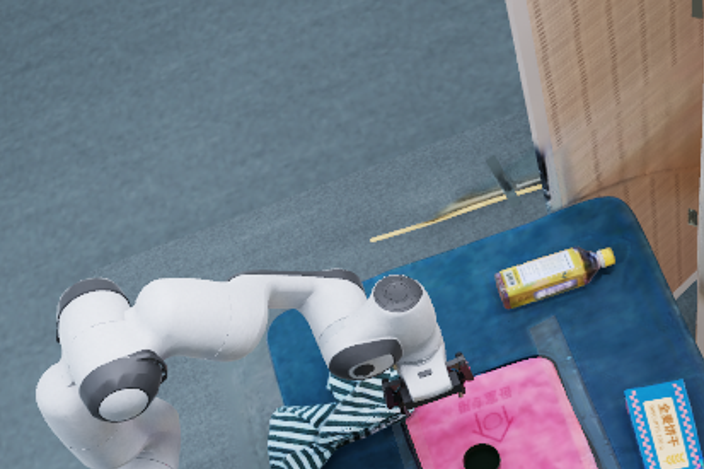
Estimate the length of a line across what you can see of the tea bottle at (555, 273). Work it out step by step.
Real size ≈ 19.6 cm
Opposite edges: (499, 292), (603, 257)
Size in the image = √((603 - 499)² + (292 - 257)²) = 110 px
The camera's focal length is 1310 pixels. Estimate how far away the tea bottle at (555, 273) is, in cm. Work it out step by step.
Depth = focal length · real size / size in the image = 1310 · 19.6 / 110 = 233.4 cm
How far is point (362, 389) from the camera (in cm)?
237.2
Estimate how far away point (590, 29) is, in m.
2.245
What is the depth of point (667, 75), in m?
2.483
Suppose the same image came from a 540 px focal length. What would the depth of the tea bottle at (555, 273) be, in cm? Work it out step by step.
Depth = focal length · real size / size in the image = 540 · 19.6 / 110 = 96.2 cm
